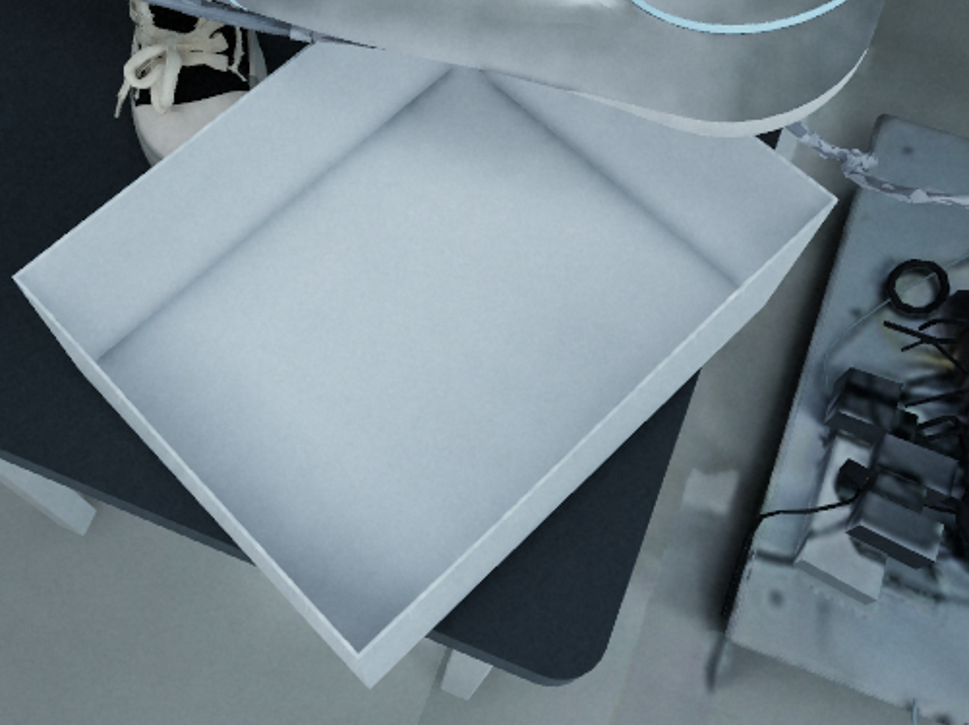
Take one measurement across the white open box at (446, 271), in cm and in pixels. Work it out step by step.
True span ≈ 30.7 cm
Endpoints: (269, 76), (612, 453)
Apparent span = √((612 − 269)² + (453 − 76)²) = 510 px
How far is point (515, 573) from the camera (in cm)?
65.9
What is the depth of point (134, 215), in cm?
63.3
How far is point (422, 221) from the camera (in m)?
0.749
